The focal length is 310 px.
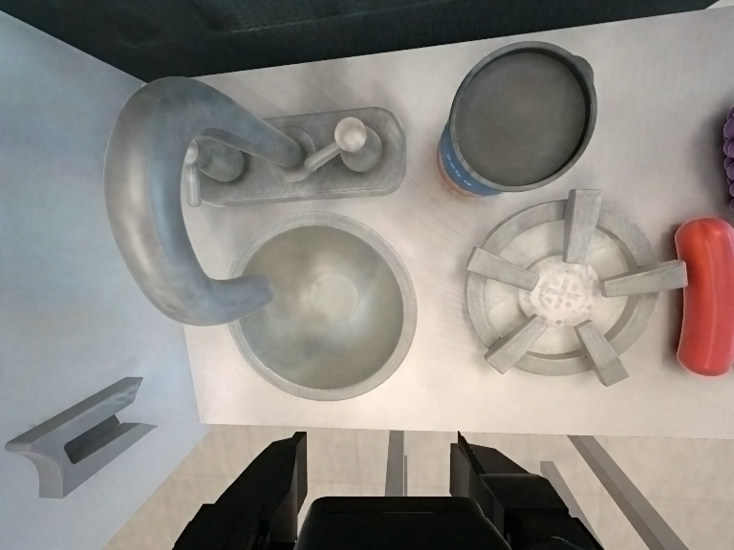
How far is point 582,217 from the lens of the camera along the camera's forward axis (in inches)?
7.83

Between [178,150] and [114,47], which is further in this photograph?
[114,47]

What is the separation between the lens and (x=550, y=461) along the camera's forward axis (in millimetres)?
790

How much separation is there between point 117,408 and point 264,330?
11.7 centimetres

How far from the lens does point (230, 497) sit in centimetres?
7.8

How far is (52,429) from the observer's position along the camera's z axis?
0.162m

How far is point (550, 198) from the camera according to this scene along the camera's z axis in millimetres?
222

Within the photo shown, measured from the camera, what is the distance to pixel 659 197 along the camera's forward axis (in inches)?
8.40

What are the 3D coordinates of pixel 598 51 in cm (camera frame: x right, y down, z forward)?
(14.9, -14.4, 20.2)

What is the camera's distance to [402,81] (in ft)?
0.720

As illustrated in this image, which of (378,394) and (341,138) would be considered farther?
(378,394)

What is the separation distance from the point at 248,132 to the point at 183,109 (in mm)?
46

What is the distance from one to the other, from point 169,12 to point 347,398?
345 millimetres

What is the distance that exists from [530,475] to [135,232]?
12.8 centimetres

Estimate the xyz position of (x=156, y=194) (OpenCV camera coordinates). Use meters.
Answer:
(-0.060, -0.023, 0.090)

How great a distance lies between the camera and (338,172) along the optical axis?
222 mm

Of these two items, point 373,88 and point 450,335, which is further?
point 450,335
